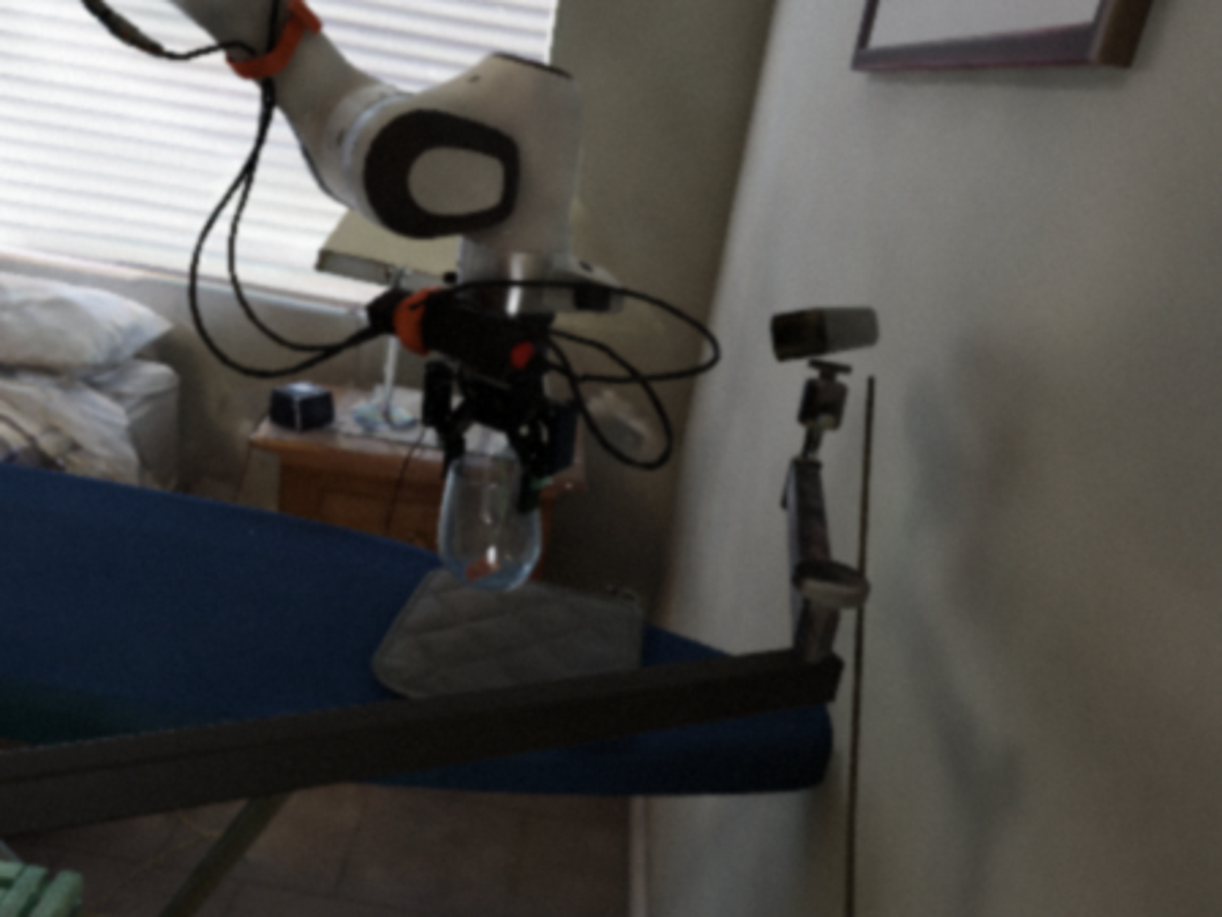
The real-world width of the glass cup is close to 0.09m.
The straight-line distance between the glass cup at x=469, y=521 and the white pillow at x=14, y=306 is 1.44m.
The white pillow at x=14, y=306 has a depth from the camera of 1.88m.
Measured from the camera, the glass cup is 0.84m away.
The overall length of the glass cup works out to 0.12m.
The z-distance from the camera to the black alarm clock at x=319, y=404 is 1.98m.
